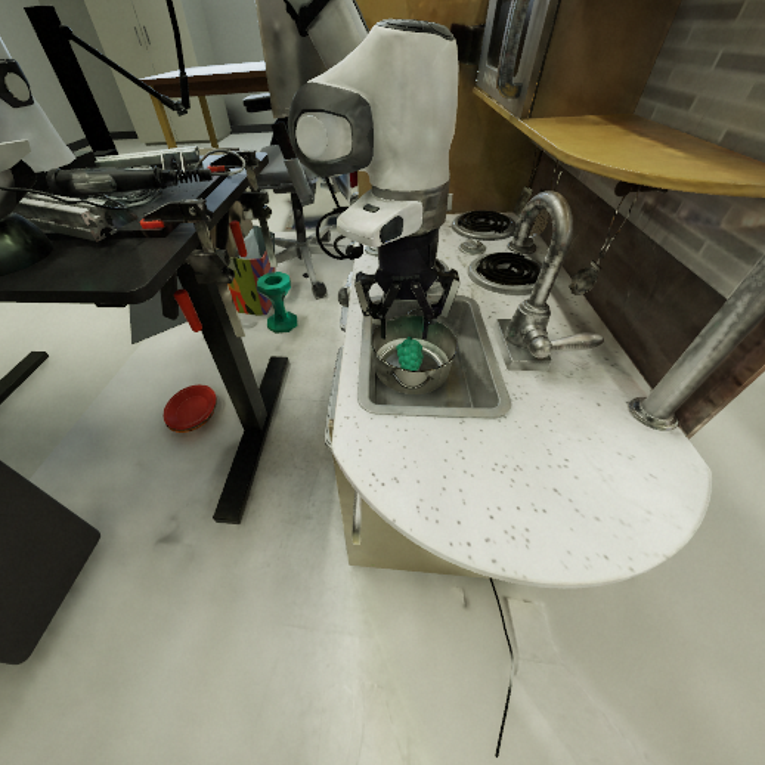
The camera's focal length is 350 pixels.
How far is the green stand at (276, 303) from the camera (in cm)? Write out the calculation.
Physical size ≈ 24.4 cm
Edges: (271, 272), (282, 332)
Apparent size = √((282 − 271)² + (332 − 272)²) = 61 px
Distance from the camera = focal length × physical size / apparent size = 350 × 24.4 / 61 = 140.0 cm
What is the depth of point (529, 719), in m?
0.620
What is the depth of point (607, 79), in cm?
41.4
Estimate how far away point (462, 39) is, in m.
0.628
